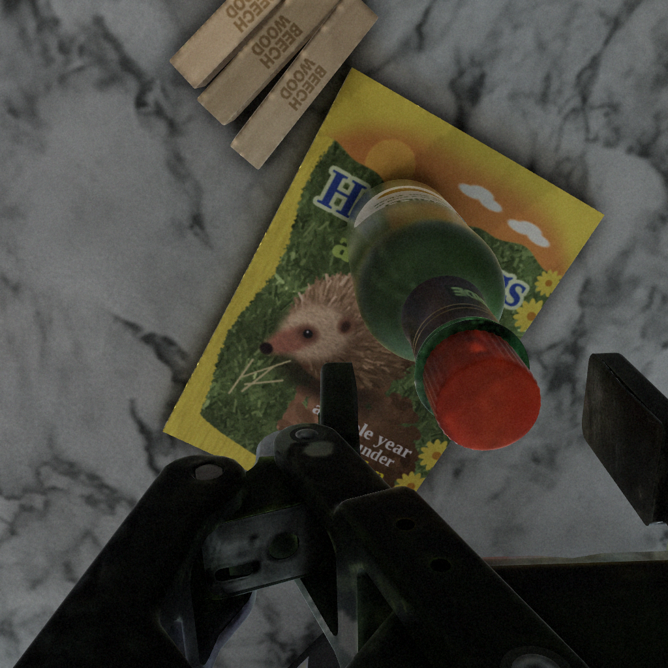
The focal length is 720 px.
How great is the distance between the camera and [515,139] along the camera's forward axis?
12.44 inches

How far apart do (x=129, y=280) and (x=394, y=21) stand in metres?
0.163

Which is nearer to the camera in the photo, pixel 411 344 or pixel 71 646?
pixel 71 646

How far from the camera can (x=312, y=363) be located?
0.342 metres

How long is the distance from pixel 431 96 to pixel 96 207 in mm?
156

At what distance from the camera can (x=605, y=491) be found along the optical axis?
38.0 cm

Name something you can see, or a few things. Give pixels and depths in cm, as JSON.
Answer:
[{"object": "block", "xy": [240, 74], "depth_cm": 28.1}, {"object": "green bottle", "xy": [401, 241], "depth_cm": 22.0}]

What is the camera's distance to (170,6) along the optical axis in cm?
29.5

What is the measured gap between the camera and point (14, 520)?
37.9 cm

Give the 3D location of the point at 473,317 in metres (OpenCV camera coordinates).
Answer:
(0.033, -0.004, 0.169)

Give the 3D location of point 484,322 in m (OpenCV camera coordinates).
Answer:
(0.035, -0.003, 0.166)

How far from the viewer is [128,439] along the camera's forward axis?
36.4cm

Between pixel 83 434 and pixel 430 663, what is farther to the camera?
pixel 83 434

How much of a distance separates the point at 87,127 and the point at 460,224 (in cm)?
17.7

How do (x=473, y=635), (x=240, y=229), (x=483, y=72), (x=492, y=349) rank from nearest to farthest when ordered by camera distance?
(x=473, y=635) < (x=492, y=349) < (x=483, y=72) < (x=240, y=229)

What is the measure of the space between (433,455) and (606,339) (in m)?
0.102

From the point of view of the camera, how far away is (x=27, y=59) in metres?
0.301

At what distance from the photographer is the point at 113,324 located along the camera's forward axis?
343mm
